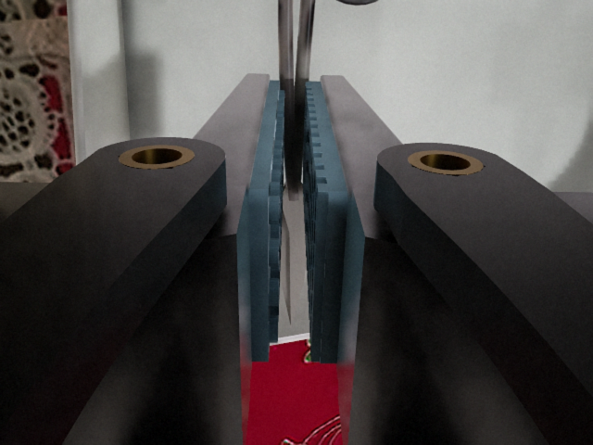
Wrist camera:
What depth would a depth sensor at the camera report for the surface at x=535, y=293? Round it.
3cm.
Based on this photo, what's the distance between the surface at x=535, y=293 and the surface at x=167, y=26?
A) 14cm
B) 6cm
C) 9cm
D) 21cm
A) 14cm
Where along the depth axis is the surface at x=167, y=26, counting from the camera?
A) 14cm
B) 28cm
A) 14cm
Guess how far the surface at x=398, y=51 is from the lens.
A) 47cm
B) 27cm
C) 16cm
D) 80cm
C) 16cm
Tell me the distance from the viewpoint to the surface at x=234, y=78.
A) 15cm
B) 7cm
A) 15cm
